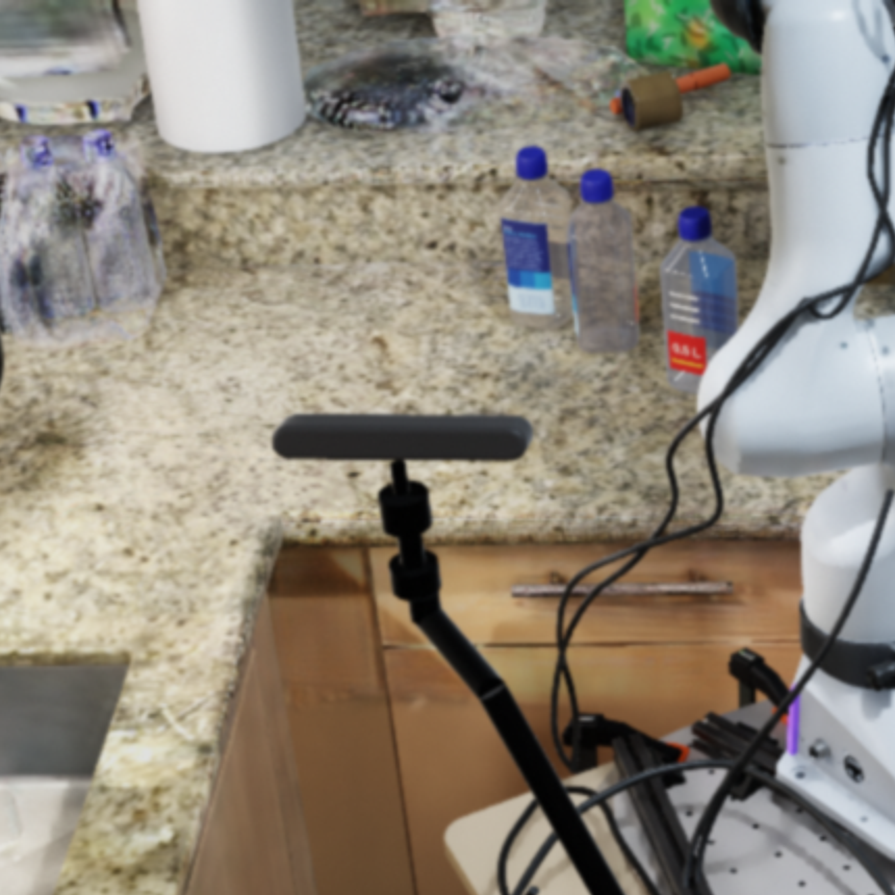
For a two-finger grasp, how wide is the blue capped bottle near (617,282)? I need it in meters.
0.06 meters
